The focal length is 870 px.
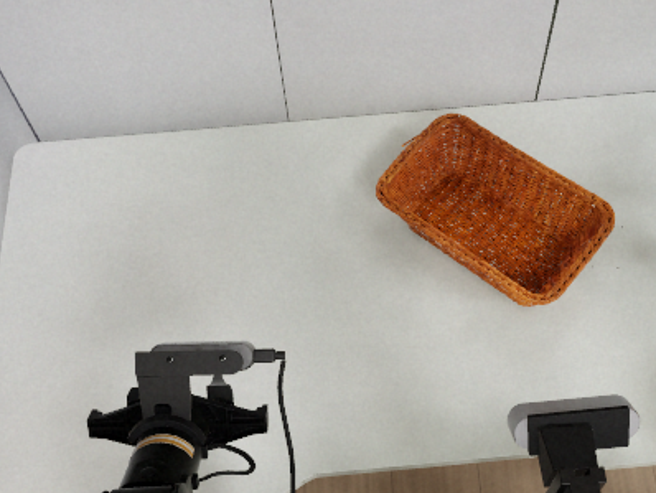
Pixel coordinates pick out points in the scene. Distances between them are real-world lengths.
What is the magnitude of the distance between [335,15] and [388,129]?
22.4cm

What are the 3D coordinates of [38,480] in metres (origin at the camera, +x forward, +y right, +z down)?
(1.117, -0.370, 0.301)

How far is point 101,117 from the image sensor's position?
4.493 feet

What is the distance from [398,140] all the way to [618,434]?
32.98 inches

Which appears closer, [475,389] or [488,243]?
[475,389]

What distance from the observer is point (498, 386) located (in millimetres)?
1140

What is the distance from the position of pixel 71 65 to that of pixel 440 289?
617mm

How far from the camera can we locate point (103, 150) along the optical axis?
4.552ft

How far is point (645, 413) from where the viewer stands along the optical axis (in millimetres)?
1107

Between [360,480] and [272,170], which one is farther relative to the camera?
[360,480]

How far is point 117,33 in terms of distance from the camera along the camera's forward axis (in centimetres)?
122.5

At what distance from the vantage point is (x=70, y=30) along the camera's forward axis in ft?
3.990

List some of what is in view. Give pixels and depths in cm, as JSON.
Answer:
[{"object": "brown wicker basket", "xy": [409, 198], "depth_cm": 125.8}]

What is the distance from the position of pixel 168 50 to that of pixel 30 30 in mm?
184

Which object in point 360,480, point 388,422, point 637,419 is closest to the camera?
point 637,419

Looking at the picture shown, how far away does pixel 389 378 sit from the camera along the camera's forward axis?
115.7 centimetres

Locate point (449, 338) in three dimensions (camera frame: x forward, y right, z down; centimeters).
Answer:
(118.1, 16.8, 12.7)

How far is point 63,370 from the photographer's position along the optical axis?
119.5 cm
